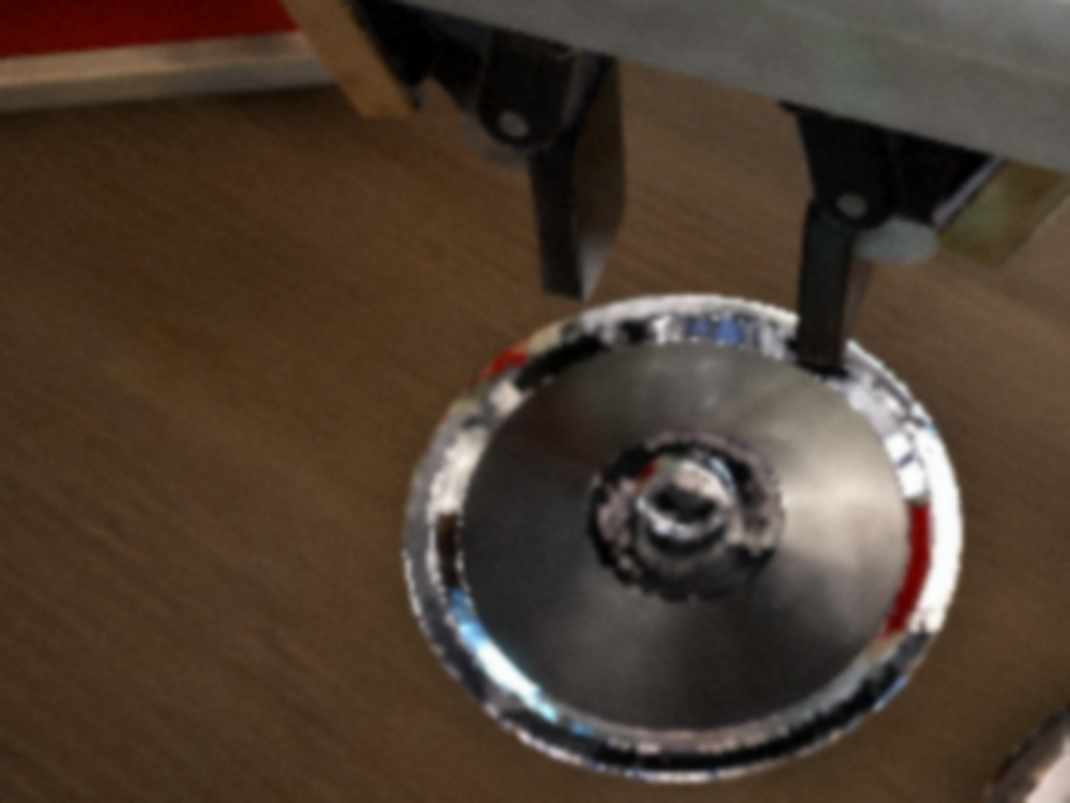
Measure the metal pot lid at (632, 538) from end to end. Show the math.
Actual size ≈ 9.8 cm
Opposite edges: (402, 538), (962, 538)
Apparent size = 962 - 402 = 560 px
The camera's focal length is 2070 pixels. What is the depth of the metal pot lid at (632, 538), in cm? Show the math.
Distance = focal length × actual size / apparent size = 2070 × 9.8 / 560 = 36.2 cm
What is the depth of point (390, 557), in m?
0.363
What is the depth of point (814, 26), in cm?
13.4
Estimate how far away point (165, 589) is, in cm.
35.7
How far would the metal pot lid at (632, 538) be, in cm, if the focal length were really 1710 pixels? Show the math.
Distance = focal length × actual size / apparent size = 1710 × 9.8 / 560 = 29.9 cm
